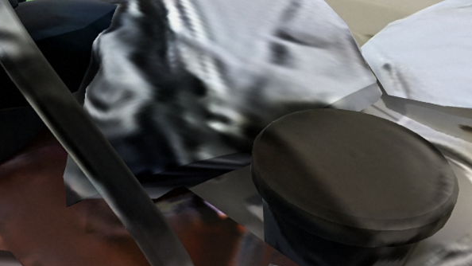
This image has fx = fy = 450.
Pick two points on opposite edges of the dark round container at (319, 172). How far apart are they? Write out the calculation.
Physical size ≈ 5.8 cm
Endpoints: (260, 132), (419, 242)
Size in pixels = √((419 − 260)² + (242 − 132)²) = 193 px
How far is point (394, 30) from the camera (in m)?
0.360
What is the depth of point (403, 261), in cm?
13.9
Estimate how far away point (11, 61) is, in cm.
8.3
